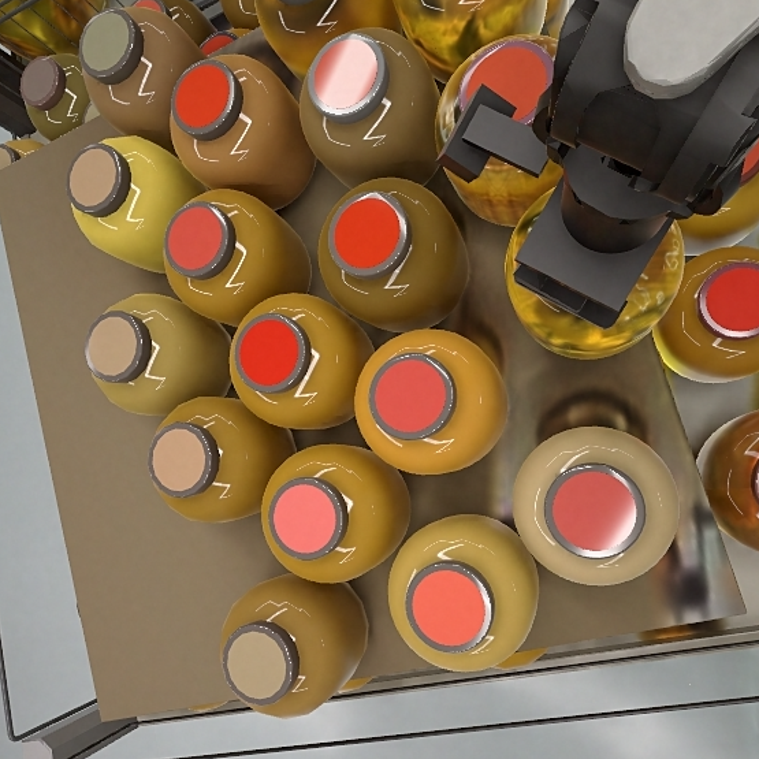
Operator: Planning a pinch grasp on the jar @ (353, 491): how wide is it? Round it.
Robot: 0.14 m
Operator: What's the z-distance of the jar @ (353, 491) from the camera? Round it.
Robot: 0.49 m
